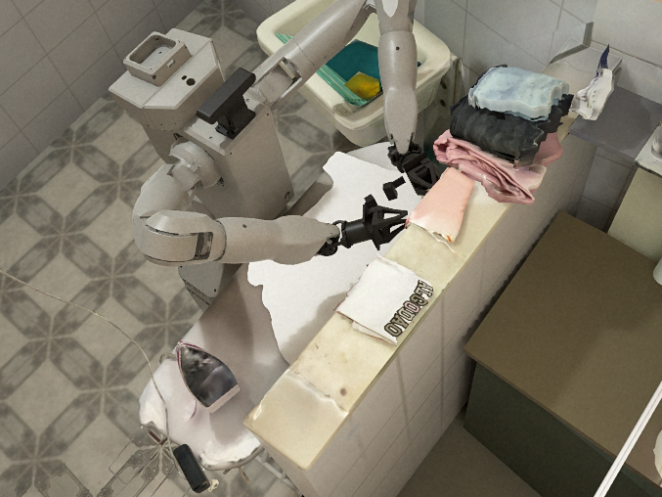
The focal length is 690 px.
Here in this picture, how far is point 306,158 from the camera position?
3284 mm

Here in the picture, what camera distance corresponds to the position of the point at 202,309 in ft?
9.386

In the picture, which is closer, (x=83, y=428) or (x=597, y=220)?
(x=597, y=220)

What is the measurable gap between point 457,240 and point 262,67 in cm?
77.6

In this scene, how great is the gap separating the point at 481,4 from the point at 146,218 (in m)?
1.203

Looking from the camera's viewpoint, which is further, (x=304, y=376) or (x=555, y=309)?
(x=555, y=309)

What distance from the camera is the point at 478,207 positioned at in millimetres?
1599

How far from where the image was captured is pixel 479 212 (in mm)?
1592

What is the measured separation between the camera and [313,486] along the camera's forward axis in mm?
1540

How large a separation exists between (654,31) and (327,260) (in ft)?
3.255

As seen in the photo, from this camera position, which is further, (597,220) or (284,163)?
(597,220)

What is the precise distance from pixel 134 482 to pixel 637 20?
2287mm

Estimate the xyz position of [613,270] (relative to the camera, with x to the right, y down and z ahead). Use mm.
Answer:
(788, 62, 1941)

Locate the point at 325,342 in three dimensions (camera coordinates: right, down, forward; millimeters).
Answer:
(-13, 203, 1483)

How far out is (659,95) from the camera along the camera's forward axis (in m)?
1.783

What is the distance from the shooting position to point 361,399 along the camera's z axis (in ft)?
4.659

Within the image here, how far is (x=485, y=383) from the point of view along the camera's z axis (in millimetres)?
2011
